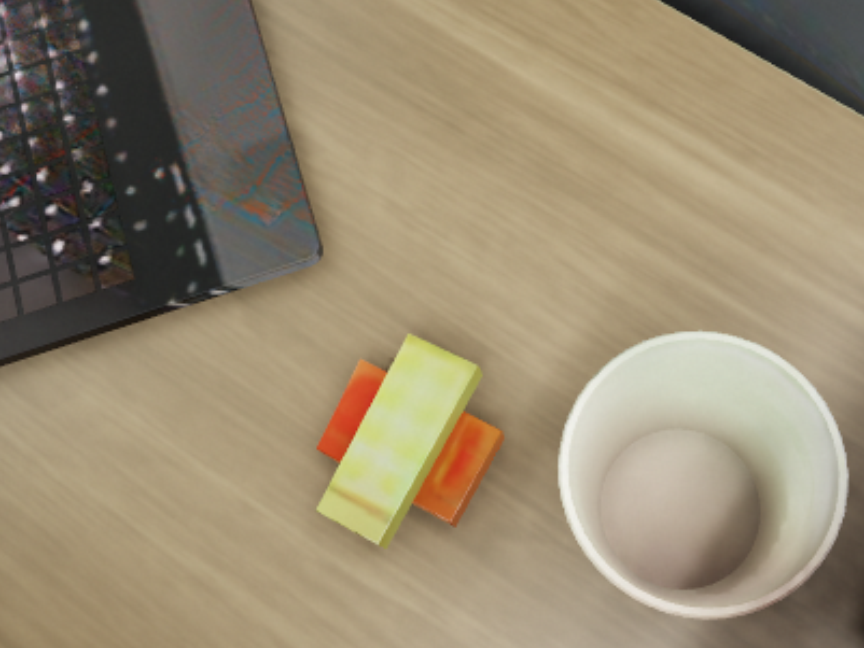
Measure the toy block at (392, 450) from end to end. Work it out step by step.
Physical size ≈ 8.1 cm
Edge pixels: (350, 529), (447, 351)
Size in pixels = √((447 − 350)² + (529 − 351)²) = 203 px
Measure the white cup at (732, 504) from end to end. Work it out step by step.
Physical size ≈ 9.5 cm
Edge pixels: (599, 371), (806, 578)
Size in pixels = √((806 − 599)² + (578 − 371)²) = 293 px
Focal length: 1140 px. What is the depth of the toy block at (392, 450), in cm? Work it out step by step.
Depth = focal length × physical size ÷ size in pixels = 1140 × 8.1 ÷ 203 = 45.5 cm
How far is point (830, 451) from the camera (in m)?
0.378
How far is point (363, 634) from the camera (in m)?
0.471
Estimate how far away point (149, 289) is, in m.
0.510
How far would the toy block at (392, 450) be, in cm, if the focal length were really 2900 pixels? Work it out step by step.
Depth = focal length × physical size ÷ size in pixels = 2900 × 8.1 ÷ 203 = 115.7 cm
